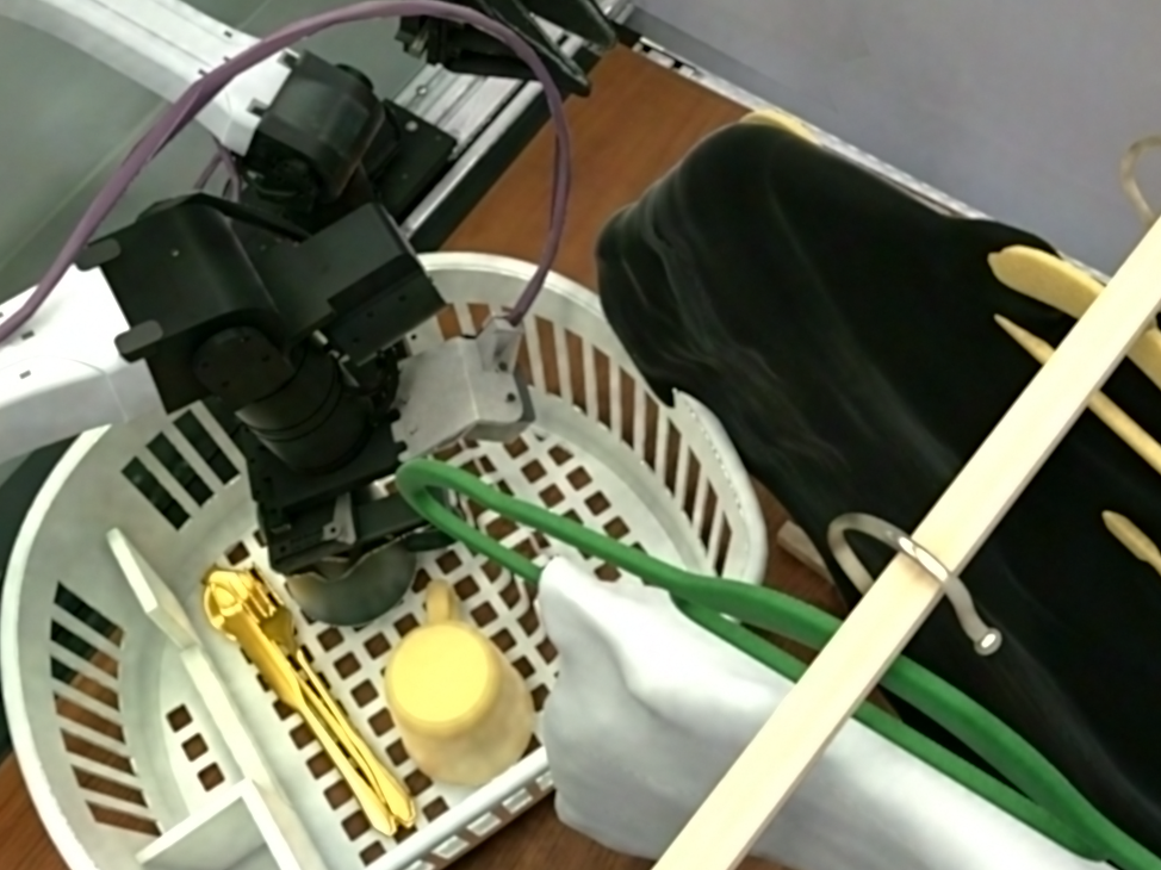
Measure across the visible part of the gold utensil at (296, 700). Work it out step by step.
Real size ≈ 20.2 cm
Opposite edges: (211, 581), (392, 835)
Apparent size = √((392 - 211)² + (835 - 581)²) = 312 px
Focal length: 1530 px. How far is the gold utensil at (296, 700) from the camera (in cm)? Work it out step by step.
Distance = focal length × real size / apparent size = 1530 × 20.2 / 312 = 99.1 cm
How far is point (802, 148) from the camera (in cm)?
58.6
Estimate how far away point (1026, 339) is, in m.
0.539
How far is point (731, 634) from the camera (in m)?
0.497
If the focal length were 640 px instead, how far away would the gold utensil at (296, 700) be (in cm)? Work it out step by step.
Distance = focal length × real size / apparent size = 640 × 20.2 / 312 = 41.4 cm
